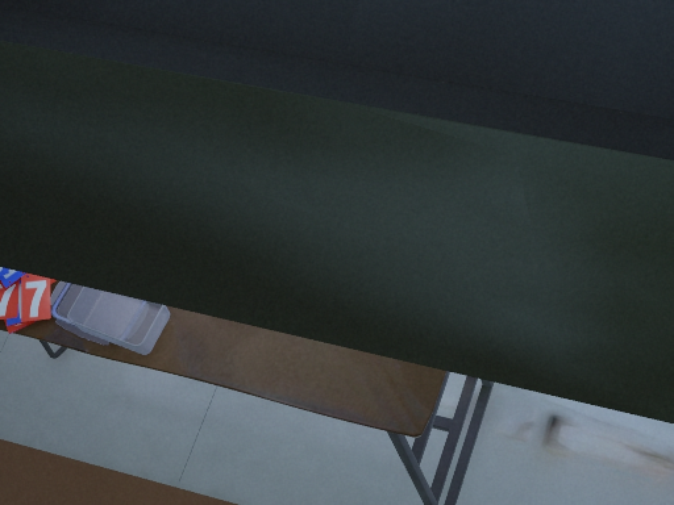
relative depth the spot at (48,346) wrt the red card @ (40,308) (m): 1.08
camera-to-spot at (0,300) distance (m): 4.25
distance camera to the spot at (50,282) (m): 4.26
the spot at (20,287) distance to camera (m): 4.26
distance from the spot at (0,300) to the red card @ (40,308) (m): 0.12
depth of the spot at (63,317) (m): 4.19
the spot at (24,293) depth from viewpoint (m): 4.24
